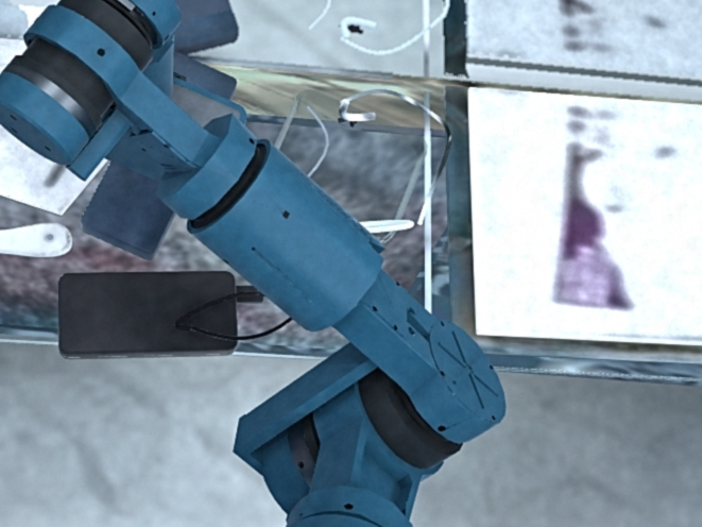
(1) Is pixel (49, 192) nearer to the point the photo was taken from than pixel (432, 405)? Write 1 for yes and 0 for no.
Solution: 0
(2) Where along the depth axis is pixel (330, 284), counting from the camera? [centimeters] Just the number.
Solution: 69.6
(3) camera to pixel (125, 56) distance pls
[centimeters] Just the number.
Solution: 63.8
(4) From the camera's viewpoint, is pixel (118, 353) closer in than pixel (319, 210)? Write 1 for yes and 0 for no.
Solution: 0
